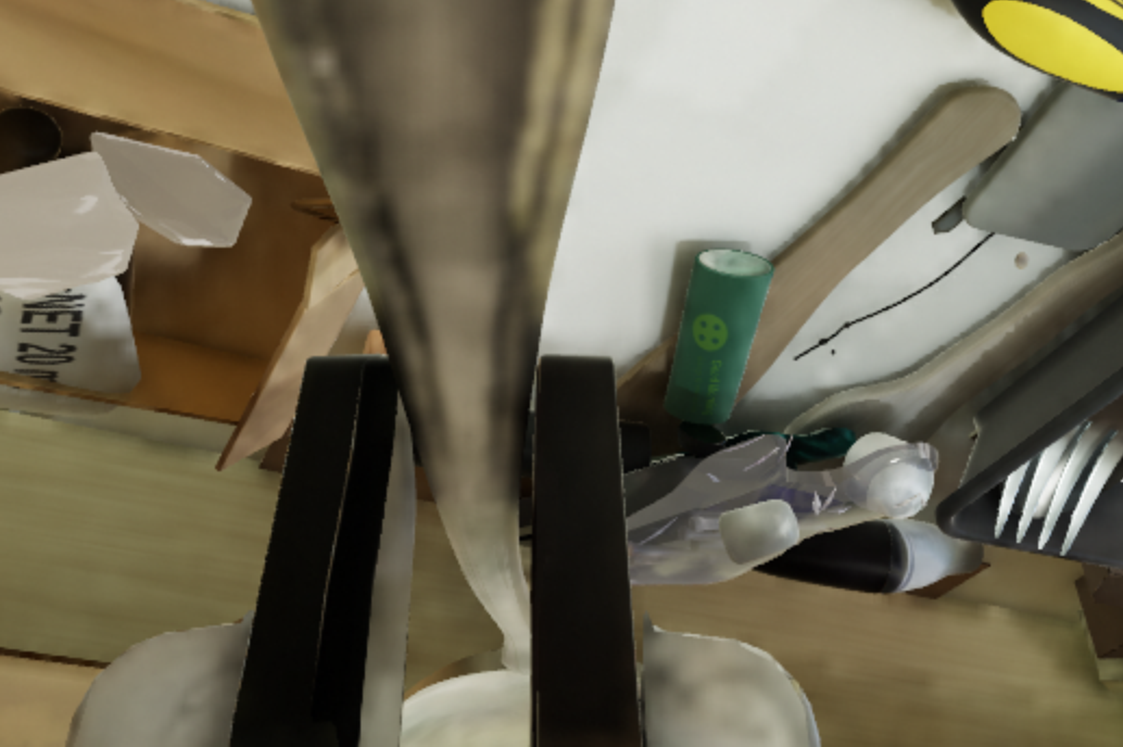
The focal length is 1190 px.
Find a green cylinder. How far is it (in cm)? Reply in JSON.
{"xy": [728, 281], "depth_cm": 39.0}
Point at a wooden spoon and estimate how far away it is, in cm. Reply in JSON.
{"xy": [1004, 339], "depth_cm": 43.2}
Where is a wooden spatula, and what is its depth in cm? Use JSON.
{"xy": [859, 226], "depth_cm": 38.7}
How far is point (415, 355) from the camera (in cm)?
9.7
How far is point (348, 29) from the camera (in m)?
0.072
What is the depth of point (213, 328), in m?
0.432
